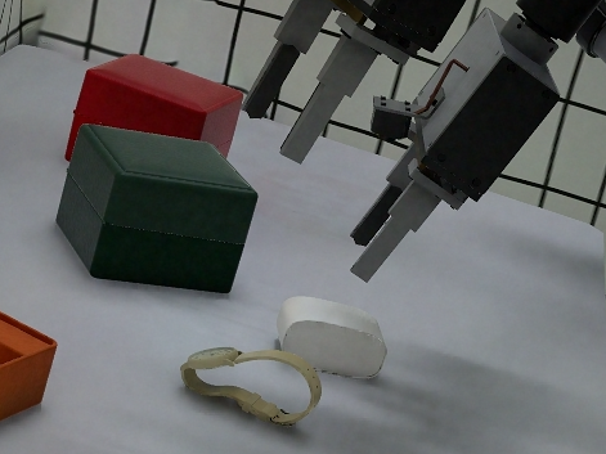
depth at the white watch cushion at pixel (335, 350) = 4.1 ft
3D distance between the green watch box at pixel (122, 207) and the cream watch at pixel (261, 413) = 0.7 ft
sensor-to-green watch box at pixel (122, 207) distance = 4.2 ft
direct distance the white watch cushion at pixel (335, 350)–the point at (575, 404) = 0.6 ft
